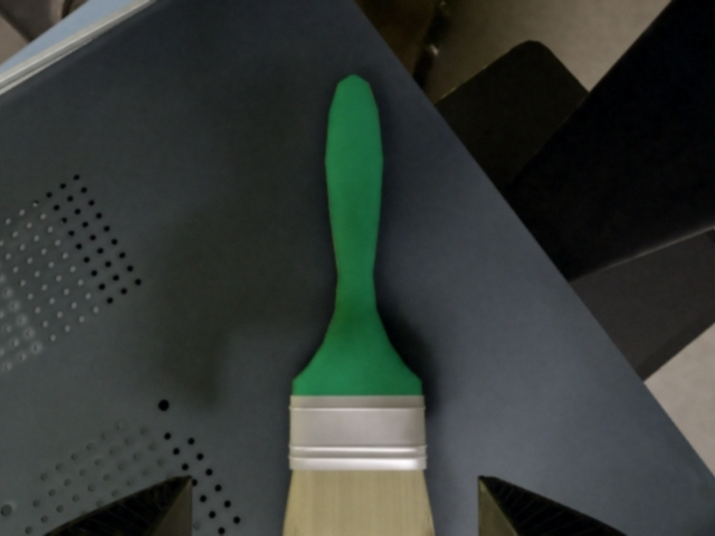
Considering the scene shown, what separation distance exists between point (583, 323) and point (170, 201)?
7.25 inches

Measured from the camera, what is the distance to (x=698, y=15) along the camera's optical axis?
32.2 centimetres

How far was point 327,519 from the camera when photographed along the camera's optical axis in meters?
0.190

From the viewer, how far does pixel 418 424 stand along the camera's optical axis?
201mm

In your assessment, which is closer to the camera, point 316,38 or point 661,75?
point 316,38

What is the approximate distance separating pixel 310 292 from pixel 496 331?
0.080 metres

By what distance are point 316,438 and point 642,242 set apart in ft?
1.380

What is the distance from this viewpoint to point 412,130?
238 mm

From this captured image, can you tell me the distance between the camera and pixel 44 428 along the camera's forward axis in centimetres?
20.7

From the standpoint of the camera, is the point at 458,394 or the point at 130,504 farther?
the point at 458,394

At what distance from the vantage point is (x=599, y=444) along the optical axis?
0.703 feet

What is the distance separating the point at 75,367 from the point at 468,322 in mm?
164

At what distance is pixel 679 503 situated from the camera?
0.693 feet

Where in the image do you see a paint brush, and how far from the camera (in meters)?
[342, 386], 0.203 meters

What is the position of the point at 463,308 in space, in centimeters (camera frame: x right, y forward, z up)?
(4.4, 22.3, -1.7)

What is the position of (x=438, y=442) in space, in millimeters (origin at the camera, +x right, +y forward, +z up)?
(32, 212, -70)

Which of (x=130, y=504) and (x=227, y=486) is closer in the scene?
(x=130, y=504)

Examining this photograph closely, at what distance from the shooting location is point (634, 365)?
0.829 m
